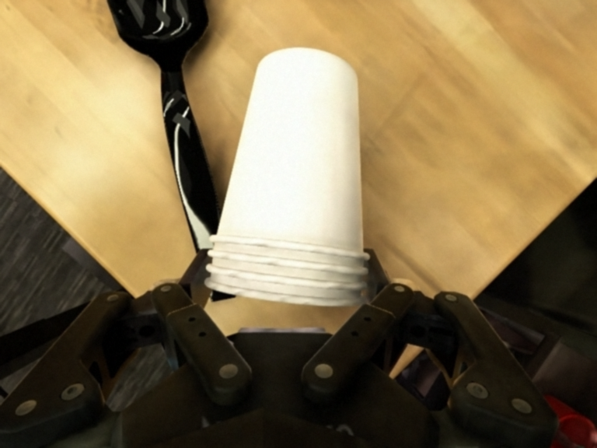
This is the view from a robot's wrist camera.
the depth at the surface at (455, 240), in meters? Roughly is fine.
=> Roughly 0.22 meters.
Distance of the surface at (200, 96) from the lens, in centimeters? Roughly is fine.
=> Depth: 21 centimeters.
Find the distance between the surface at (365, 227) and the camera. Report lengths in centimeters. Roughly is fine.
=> Depth: 22 centimeters.
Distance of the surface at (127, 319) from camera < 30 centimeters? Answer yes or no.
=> Yes.
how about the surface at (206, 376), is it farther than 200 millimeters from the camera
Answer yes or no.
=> No.
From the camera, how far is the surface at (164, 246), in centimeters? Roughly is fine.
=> The surface at (164, 246) sits about 22 centimeters away.
